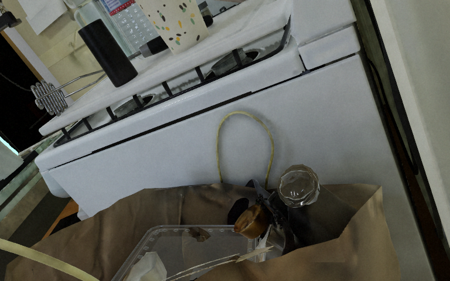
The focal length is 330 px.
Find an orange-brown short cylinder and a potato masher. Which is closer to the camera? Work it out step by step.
Orange-brown short cylinder: pixel (249, 229), depth ≈ 41.6 cm
Potato masher: pixel (51, 92), depth ≈ 50.8 cm
Comparison: 41.6 < 50.8
Answer: orange-brown short cylinder
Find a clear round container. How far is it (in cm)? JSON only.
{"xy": [297, 182], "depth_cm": 31.5}
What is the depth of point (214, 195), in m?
0.50
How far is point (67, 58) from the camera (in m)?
2.16
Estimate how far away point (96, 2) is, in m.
1.08
